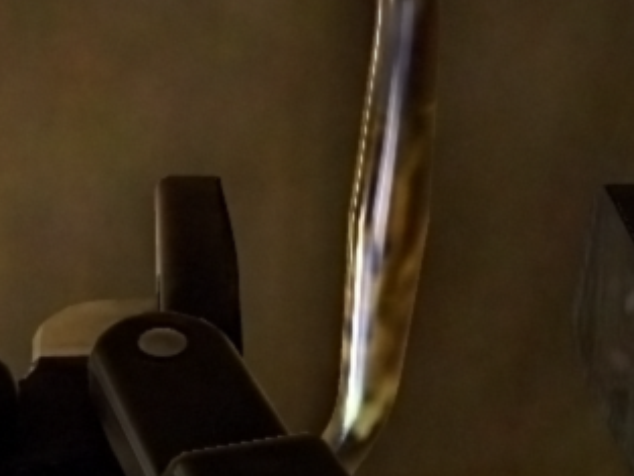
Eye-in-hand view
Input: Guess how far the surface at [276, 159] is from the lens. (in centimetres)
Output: That's 19.4 centimetres.
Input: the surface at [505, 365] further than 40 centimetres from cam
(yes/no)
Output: No.
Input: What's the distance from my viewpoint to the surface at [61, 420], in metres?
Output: Depth: 0.122 metres.
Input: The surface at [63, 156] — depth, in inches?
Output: I'd say 7.2 inches.
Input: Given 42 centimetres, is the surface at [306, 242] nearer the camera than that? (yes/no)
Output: Yes.
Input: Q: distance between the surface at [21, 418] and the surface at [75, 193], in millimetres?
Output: Looks like 67 millimetres.
